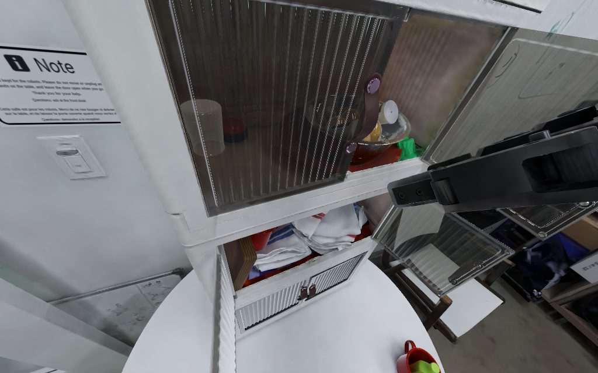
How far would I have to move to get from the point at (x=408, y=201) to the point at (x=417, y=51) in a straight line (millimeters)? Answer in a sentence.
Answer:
Taking depth into account, the point at (x=408, y=201) and the point at (x=417, y=51) are 395 millimetres apart.
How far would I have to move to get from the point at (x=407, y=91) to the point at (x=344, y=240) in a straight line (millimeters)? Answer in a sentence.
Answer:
Taking depth into account, the point at (x=407, y=91) and the point at (x=344, y=240) are 375 millimetres apart.
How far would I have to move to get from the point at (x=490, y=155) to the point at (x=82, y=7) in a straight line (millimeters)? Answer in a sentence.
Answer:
Taking depth into account, the point at (x=490, y=155) and the point at (x=82, y=7) are 208 millimetres apart.
